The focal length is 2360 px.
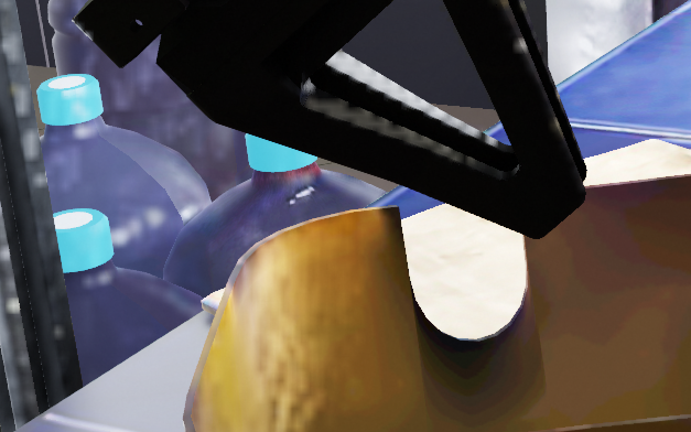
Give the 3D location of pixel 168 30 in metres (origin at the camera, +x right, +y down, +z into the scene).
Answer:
(-0.036, -0.037, 0.475)

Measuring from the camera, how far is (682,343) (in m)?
0.646

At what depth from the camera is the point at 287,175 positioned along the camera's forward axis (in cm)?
200.3

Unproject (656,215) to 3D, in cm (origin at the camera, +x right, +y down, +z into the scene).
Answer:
(8.4, 0.0, 63.7)

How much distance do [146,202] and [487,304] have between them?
4.449ft

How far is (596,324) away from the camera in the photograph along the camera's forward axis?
0.645 m

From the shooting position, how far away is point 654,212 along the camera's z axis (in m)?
0.637

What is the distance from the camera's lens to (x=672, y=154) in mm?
910

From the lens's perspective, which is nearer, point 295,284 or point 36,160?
point 295,284

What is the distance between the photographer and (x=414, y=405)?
653 millimetres

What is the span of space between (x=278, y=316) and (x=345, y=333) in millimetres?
23

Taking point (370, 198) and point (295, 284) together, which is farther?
point (370, 198)

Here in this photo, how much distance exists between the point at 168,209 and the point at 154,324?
13.79 inches

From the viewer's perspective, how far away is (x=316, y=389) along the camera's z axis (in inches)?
25.35

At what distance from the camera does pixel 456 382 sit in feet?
2.134

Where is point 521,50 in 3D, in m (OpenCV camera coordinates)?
(0.035, -0.033, 0.473)

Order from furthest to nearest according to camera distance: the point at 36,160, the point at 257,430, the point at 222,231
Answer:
the point at 222,231, the point at 36,160, the point at 257,430

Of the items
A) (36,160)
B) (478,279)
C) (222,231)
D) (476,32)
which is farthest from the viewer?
(222,231)

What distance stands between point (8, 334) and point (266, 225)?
71.9cm

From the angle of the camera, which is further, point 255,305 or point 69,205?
point 69,205

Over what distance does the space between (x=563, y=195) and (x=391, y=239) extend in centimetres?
15.4

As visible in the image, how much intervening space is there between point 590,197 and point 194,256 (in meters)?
1.379

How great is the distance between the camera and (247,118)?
471 mm
